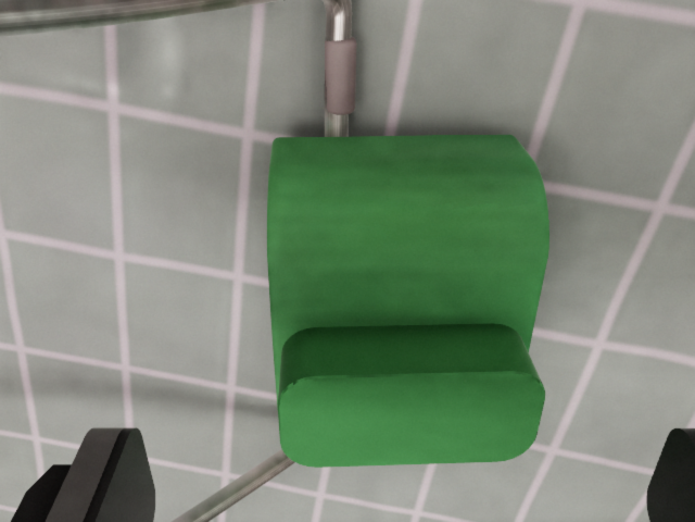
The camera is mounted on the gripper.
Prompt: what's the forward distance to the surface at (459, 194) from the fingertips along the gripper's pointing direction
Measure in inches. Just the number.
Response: 2.0

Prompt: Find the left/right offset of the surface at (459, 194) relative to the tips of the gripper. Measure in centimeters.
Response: right 1.6

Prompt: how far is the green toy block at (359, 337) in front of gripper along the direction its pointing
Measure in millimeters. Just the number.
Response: 37

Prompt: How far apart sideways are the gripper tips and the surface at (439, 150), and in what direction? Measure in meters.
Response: right 0.013

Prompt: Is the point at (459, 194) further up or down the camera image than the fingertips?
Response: up

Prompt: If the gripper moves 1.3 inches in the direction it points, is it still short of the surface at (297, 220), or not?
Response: yes

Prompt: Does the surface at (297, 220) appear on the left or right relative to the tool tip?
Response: left

